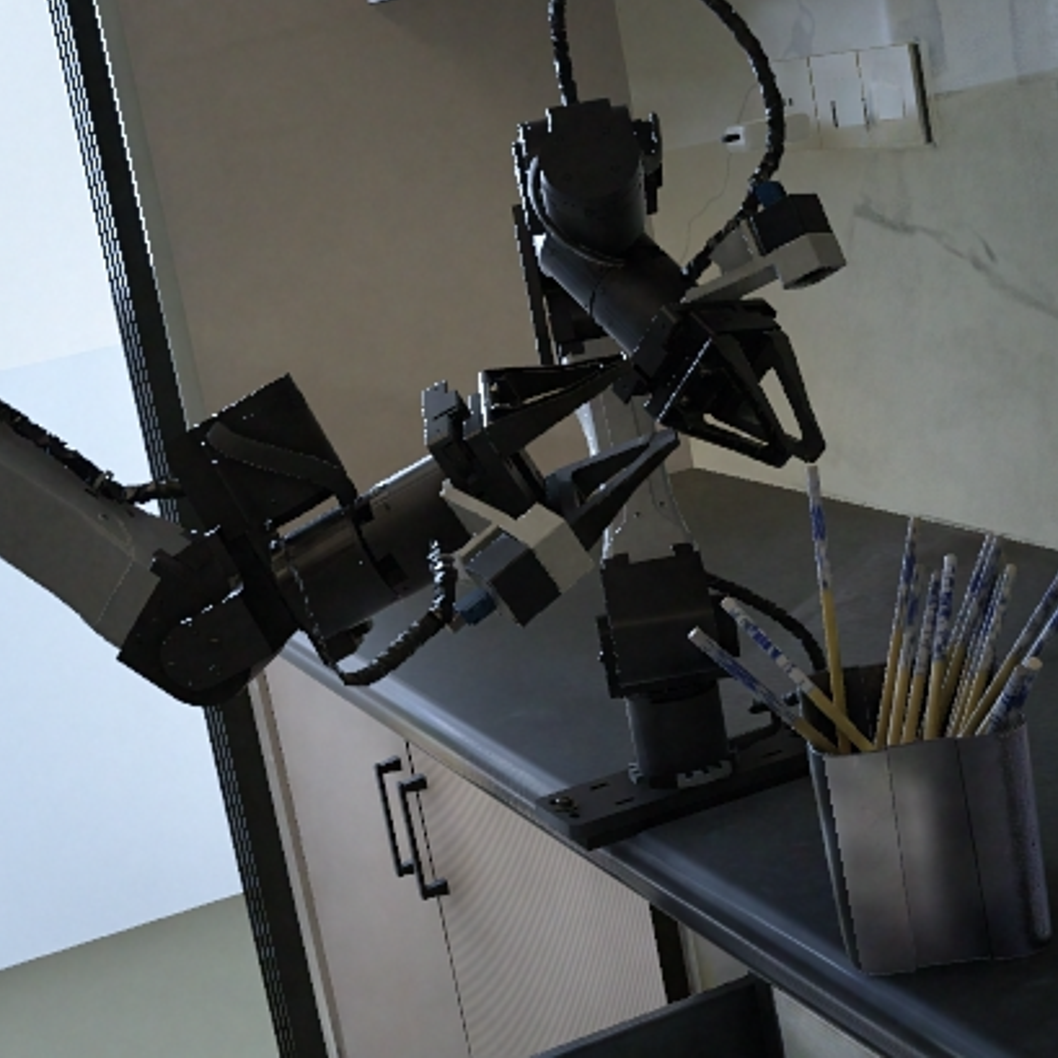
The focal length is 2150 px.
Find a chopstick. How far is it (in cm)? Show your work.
Position in the image: (994, 560)
Opposite edges: (939, 714), (1001, 535)
Apparent size = √((1001 − 939)² + (714 − 535)²) = 189 px
Actual size ≈ 11.3 cm
Depth = focal length × actual size / apparent size = 2150 × 11.3 / 189 = 128.5 cm
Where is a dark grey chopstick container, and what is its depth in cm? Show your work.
Position in the image: (935, 834)
Opposite edges: (823, 834), (1036, 803)
Apparent size = √((1036 − 823)² + (834 − 803)²) = 215 px
Actual size ≈ 10.9 cm
Depth = focal length × actual size / apparent size = 2150 × 10.9 / 215 = 109.0 cm
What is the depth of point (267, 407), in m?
1.042
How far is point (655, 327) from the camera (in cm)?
119.2
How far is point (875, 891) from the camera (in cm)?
110.9
